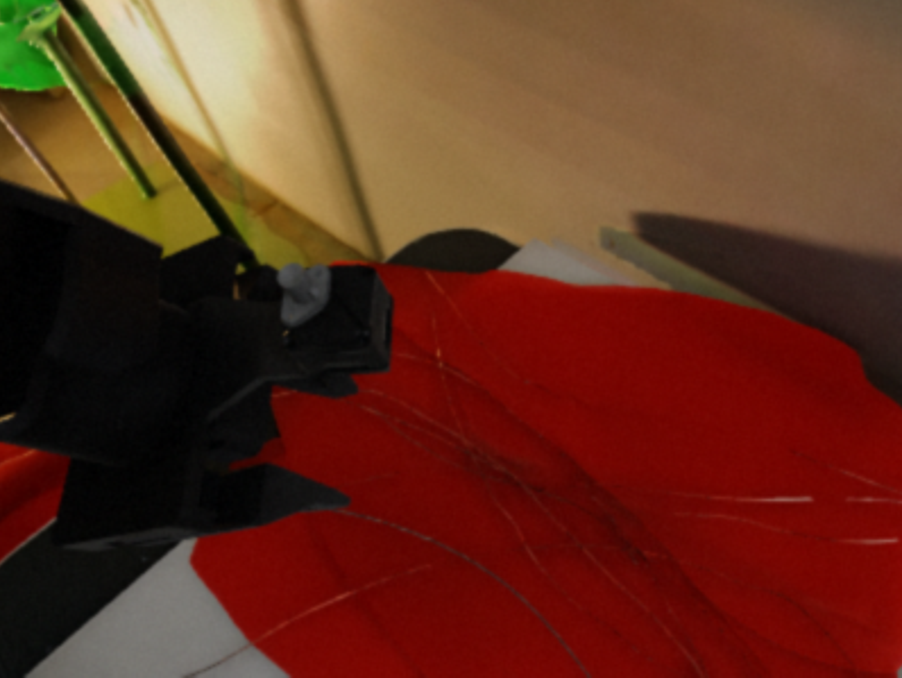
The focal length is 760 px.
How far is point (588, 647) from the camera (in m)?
0.35
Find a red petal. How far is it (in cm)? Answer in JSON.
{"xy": [644, 382], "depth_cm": 43.6}
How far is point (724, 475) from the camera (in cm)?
39.3
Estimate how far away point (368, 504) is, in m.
0.41
